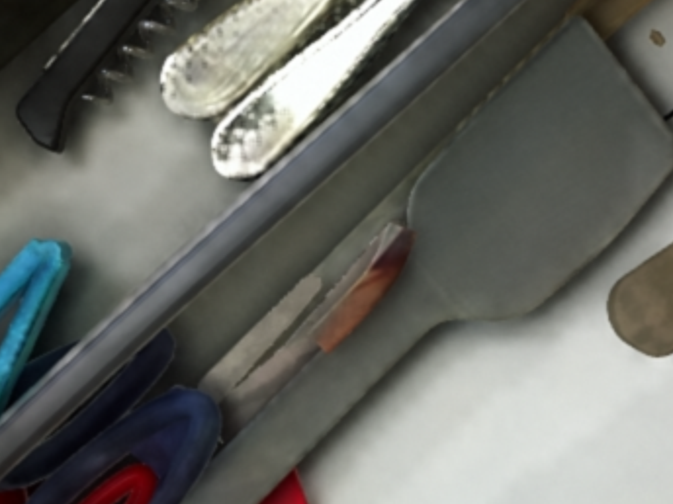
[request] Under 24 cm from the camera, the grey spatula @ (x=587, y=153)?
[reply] No
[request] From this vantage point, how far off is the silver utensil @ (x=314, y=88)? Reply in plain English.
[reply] Maybe 57.7 cm.
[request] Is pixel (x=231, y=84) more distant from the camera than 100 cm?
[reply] No
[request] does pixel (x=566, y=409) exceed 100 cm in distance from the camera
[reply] No
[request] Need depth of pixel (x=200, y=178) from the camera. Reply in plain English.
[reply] It's about 58.9 cm away.
